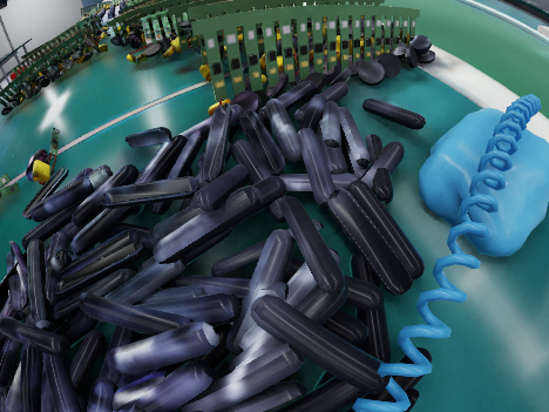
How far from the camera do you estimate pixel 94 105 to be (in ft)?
0.420

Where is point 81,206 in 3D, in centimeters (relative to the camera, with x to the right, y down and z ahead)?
(-6.0, 0.1, 6.8)

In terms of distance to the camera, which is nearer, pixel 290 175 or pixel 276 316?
pixel 276 316

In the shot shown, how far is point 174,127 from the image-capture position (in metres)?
0.101

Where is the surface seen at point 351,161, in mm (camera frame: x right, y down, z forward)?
(22, -13, 73)

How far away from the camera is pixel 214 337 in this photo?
0.041m

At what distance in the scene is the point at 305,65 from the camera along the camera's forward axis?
0.096 meters

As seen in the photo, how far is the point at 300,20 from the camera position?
83mm

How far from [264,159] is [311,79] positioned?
0.048m

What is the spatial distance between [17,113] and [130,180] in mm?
243

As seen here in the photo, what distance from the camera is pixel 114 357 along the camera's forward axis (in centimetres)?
4.1

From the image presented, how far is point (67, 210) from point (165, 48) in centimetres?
13.0

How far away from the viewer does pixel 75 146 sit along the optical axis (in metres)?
0.105

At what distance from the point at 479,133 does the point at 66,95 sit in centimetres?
25.2

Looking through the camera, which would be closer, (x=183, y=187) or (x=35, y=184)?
(x=183, y=187)

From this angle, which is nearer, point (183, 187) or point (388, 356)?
point (388, 356)

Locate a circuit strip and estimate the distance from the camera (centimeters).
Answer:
[365,63], 10.3 centimeters

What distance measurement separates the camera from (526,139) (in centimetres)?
5.8
